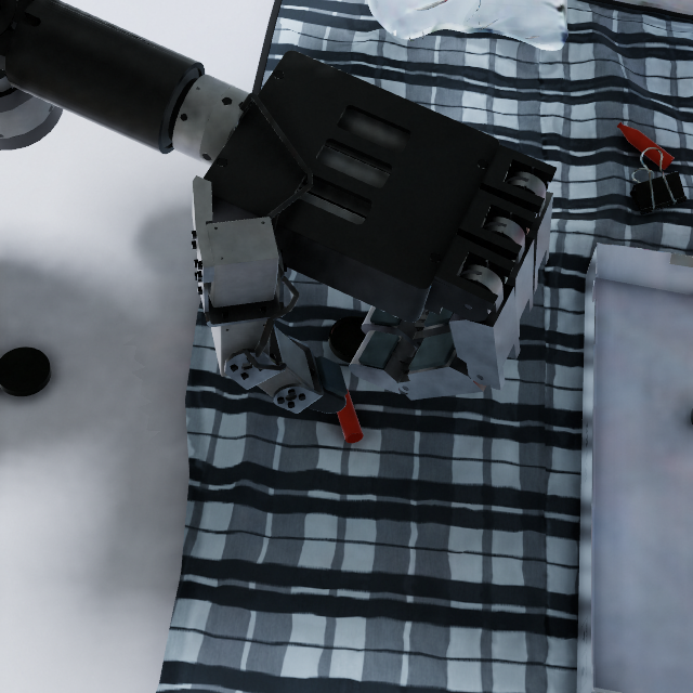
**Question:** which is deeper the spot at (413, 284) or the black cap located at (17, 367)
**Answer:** black cap located at (17, 367)

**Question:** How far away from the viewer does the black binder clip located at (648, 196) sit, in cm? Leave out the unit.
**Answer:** 81.0

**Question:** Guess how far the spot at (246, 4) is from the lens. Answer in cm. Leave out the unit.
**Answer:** 93.9

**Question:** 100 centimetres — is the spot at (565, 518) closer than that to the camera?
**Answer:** yes

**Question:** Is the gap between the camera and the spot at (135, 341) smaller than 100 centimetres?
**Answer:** yes

